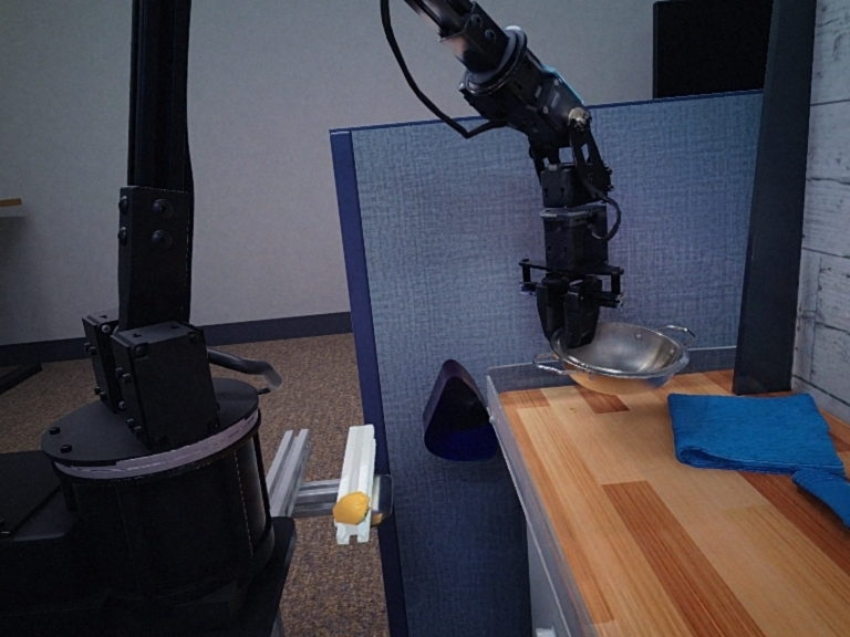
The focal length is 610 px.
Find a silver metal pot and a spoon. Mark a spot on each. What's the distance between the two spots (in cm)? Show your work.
Silver metal pot: pixel (612, 351), depth ~ 49.8 cm
Spoon: pixel (840, 490), depth ~ 33.0 cm
Difference across the image ~ 9.8 cm
Depth difference = 49.8 - 33.0 = 16.8 cm
Total distance = sqrt(difference across the image**2 + depth difference**2) = sqrt(9.8**2 + 16.8**2) = 19.4 cm
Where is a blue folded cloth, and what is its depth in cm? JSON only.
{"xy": [715, 445], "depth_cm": 40.4}
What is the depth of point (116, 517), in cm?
26.6
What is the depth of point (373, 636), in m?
0.979
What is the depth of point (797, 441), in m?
0.400
